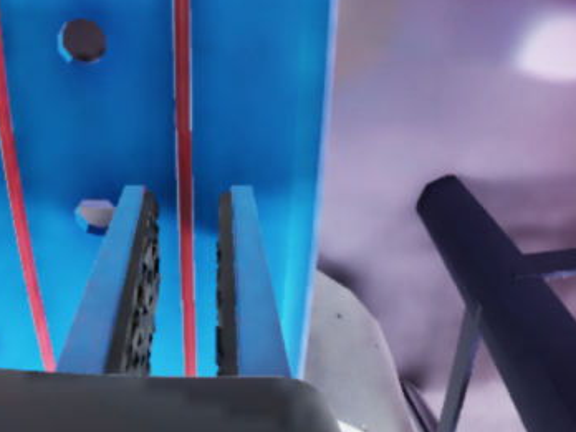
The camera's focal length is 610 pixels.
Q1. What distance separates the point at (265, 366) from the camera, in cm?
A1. 7.8 centimetres

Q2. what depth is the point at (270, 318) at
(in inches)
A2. 3.4 inches

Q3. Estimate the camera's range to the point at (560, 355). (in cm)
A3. 45.9 centimetres

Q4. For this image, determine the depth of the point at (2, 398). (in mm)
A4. 24 millimetres

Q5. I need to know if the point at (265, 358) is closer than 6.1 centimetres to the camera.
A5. Nope

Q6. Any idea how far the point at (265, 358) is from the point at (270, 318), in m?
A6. 0.008 metres

